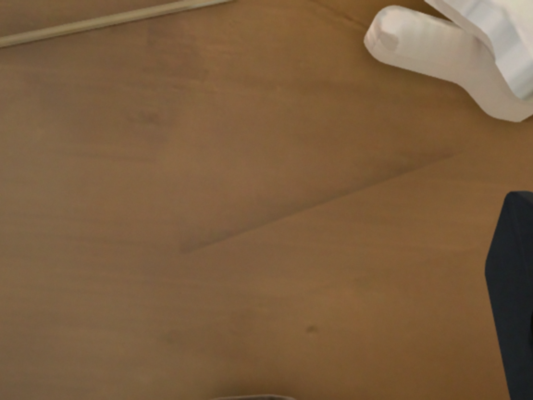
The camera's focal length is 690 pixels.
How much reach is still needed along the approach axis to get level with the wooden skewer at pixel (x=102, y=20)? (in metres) 0.175
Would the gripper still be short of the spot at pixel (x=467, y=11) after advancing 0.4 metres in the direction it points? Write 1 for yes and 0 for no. 0
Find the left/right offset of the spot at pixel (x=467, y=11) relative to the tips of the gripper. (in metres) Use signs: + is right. 0.083
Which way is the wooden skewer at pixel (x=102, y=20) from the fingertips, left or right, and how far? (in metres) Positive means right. -0.044
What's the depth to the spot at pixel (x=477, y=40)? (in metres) 0.239
